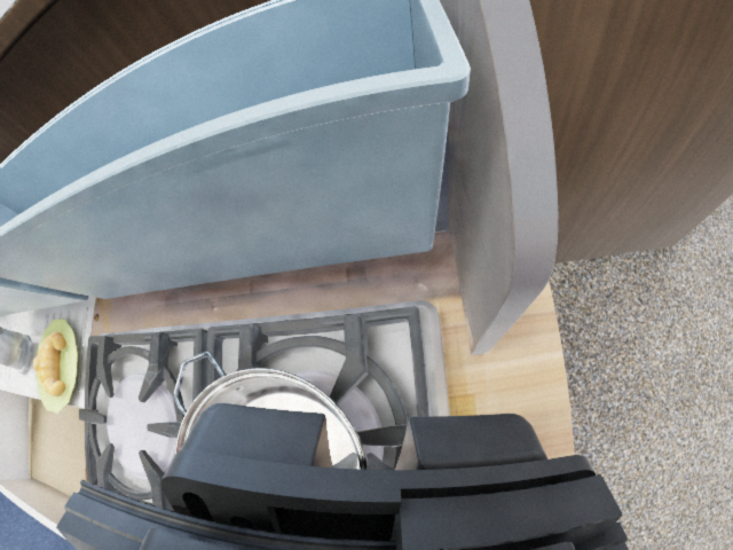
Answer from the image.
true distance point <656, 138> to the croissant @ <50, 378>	28.4 in
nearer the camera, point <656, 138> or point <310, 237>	point <310, 237>
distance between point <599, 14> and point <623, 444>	29.9 in
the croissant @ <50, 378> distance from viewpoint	9.4 in
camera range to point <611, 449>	22.0 in
